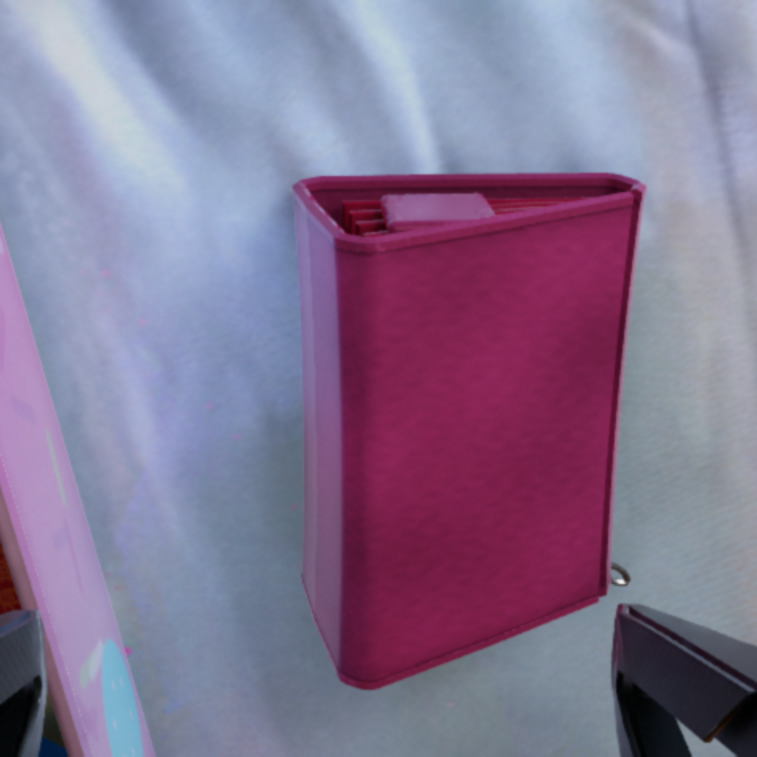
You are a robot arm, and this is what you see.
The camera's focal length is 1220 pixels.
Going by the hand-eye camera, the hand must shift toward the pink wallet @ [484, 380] up.
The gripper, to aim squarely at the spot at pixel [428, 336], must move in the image up.
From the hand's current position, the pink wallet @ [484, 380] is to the right.
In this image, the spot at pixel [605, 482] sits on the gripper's right.
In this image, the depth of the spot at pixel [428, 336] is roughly 22.4 centimeters.
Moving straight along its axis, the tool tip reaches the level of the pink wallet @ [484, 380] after 5.8 centimeters.
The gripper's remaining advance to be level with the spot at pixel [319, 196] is 8.7 centimeters.
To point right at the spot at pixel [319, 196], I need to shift 0.4 centimeters left and 5.6 centimeters up.
